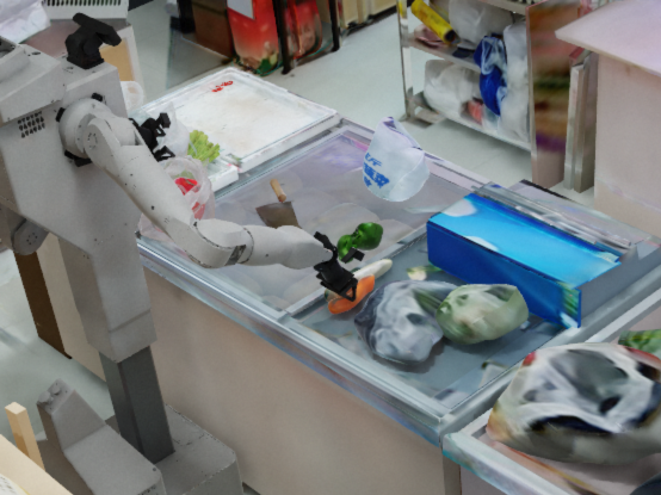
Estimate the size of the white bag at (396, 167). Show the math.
Physical size ≈ 21.9 cm
Endpoints: (371, 142), (419, 190)
Size in the image = √((419 - 371)² + (190 - 142)²) = 68 px
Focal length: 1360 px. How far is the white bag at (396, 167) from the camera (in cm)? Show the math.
Distance from the camera = focal length · physical size / size in the image = 1360 · 21.9 / 68 = 438.0 cm
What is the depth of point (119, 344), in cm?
403.4
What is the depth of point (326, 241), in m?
3.718
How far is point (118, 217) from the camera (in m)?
3.823
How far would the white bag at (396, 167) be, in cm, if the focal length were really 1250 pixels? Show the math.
Distance from the camera = focal length · physical size / size in the image = 1250 · 21.9 / 68 = 402.6 cm
